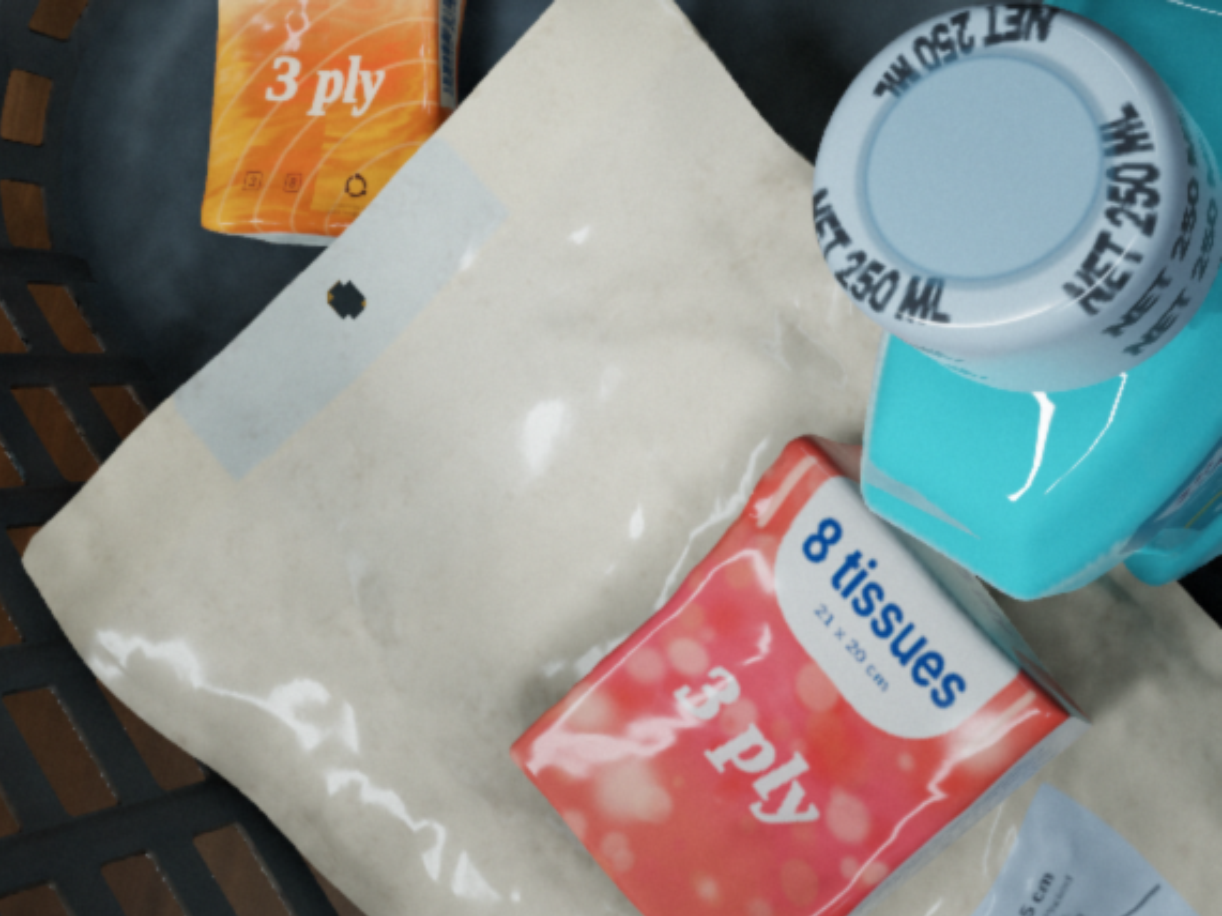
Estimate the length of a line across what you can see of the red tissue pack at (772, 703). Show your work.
Physical size ≈ 5.4 cm
Endpoints: (676, 588), (915, 875)
Size in the image = √((915 - 676)² + (875 - 588)²) = 373 px
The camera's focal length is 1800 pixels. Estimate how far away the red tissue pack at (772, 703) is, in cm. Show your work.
Depth = focal length × physical size / size in the image = 1800 × 5.4 / 373 = 26.1 cm
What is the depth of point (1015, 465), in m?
0.189
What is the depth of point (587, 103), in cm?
31.1
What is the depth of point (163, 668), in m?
0.329
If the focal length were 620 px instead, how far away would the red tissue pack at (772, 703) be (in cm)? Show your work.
Depth = focal length × physical size / size in the image = 620 × 5.4 / 373 = 9.0 cm
